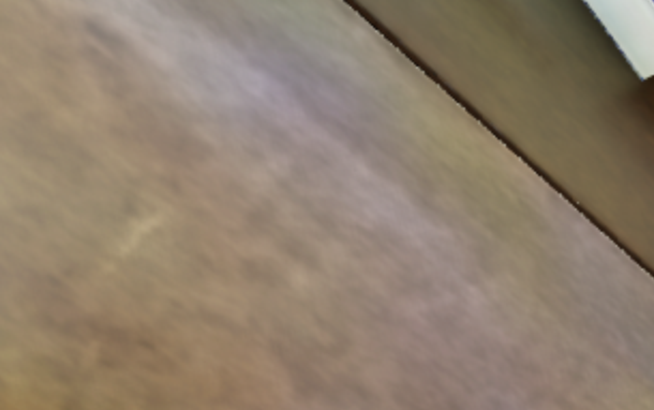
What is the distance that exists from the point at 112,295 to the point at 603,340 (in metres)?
0.168

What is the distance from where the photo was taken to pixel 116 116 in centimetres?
25.3

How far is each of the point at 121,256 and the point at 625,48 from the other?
7.78 inches

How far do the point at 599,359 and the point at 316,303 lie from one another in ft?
0.352

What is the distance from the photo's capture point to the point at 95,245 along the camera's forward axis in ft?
0.809

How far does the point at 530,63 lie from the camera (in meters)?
0.299

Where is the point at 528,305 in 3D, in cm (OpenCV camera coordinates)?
(7.0, 3.5, 28.5)

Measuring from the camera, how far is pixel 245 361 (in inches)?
10.02

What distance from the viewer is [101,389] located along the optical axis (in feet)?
0.794

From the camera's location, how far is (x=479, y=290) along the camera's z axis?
0.280 m

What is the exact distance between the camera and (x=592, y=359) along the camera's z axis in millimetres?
290

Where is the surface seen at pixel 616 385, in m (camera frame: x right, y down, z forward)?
(0.105, 0.065, 0.292)

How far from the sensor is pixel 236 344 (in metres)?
0.254

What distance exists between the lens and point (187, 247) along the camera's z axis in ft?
0.833

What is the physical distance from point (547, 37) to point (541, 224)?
0.070m

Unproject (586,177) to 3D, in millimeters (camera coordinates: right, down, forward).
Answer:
(96, -10, 300)
